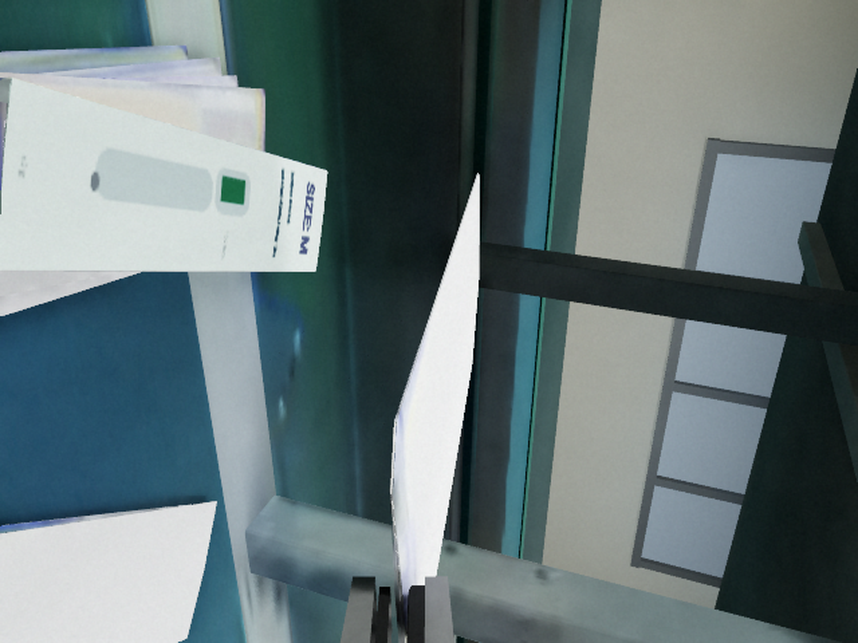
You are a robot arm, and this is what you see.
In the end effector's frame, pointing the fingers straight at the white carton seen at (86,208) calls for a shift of 9.6 cm to the left and 3.6 cm up.
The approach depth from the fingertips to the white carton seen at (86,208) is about 11.1 cm.
